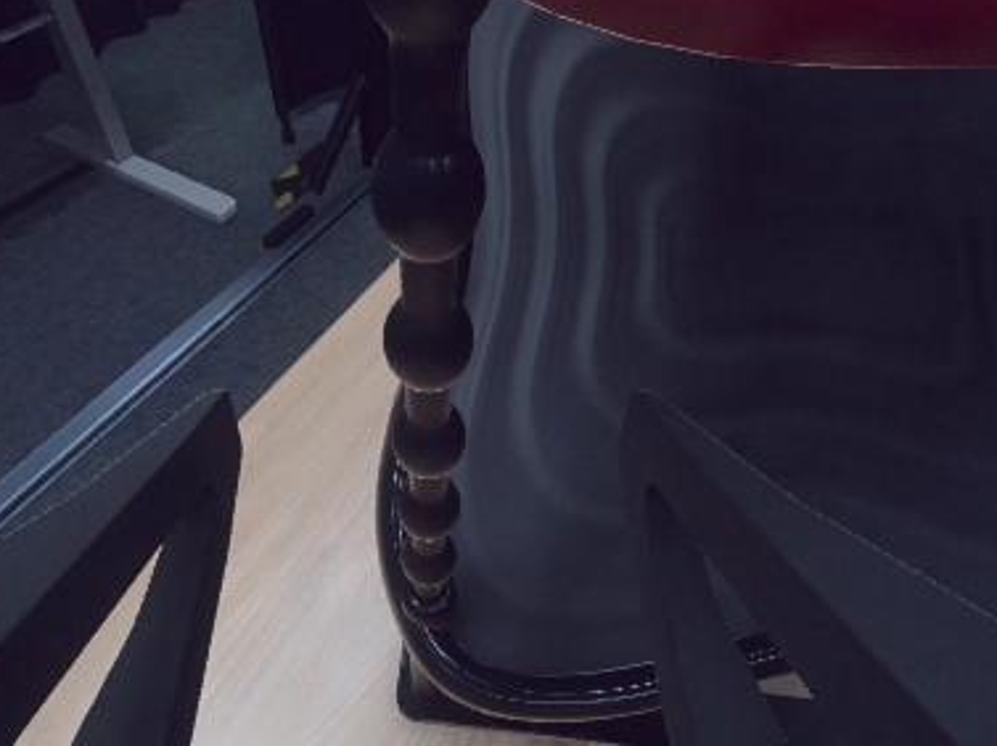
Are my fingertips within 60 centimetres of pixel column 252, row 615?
Yes.
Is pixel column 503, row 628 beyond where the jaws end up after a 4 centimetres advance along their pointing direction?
No.
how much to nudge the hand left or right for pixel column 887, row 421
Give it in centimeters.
right by 15.2
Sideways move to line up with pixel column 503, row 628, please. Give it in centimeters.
right by 2.4
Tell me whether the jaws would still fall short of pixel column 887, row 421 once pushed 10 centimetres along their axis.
No.
